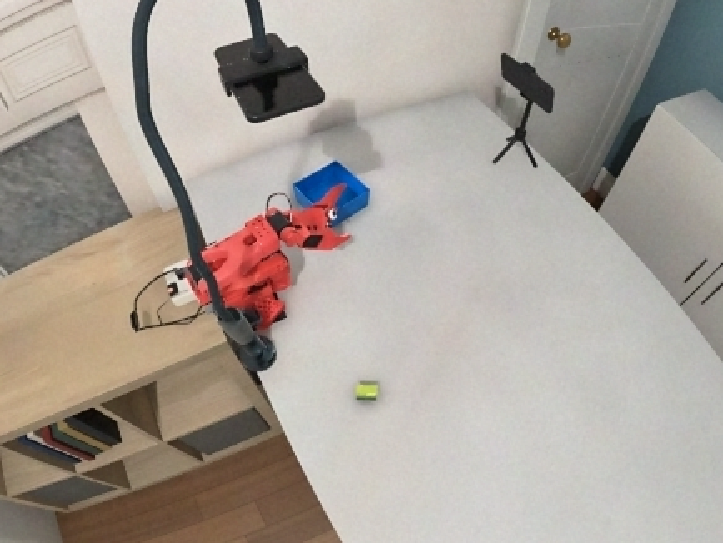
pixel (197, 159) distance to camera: 87.8 cm
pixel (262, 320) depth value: 70.7 cm
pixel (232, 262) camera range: 58.3 cm
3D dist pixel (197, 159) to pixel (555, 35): 100.9 cm
